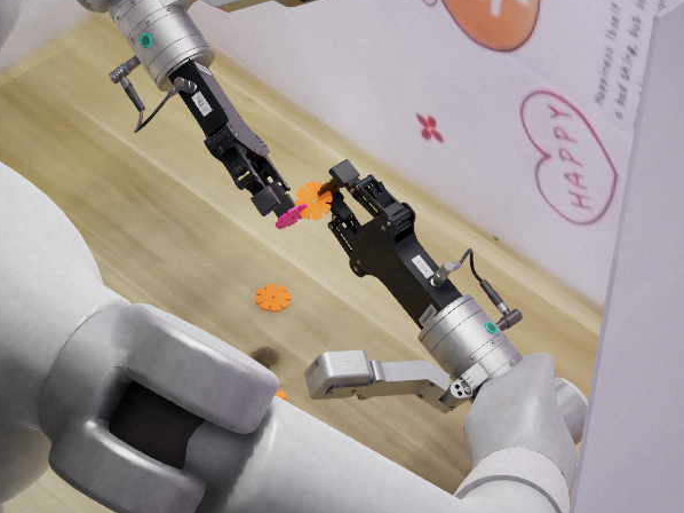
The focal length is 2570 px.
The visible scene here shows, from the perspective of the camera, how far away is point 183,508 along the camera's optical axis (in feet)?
5.229

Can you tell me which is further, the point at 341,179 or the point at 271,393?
the point at 341,179

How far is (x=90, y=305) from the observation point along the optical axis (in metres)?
1.617

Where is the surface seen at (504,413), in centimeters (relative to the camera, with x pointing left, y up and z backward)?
(-12.5, -12.0, -196.4)

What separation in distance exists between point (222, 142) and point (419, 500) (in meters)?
0.526

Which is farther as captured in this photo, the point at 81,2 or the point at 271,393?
the point at 81,2

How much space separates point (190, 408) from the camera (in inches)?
62.08

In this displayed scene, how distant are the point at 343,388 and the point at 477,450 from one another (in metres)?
0.136

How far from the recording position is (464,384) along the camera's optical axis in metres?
2.070

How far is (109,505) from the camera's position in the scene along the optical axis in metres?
1.572

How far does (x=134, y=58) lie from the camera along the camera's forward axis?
2.198m

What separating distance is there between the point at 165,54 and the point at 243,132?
0.093m

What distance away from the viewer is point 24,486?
1762mm

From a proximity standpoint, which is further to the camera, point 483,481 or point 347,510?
point 483,481

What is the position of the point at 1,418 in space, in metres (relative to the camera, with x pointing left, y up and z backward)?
(0.217, -0.103, -1.643)

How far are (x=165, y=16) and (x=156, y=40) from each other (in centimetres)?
2.3

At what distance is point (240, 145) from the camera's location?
2.173m

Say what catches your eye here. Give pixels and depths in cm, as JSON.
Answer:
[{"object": "orange snowflake block", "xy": [265, 301], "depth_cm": 235.1}]
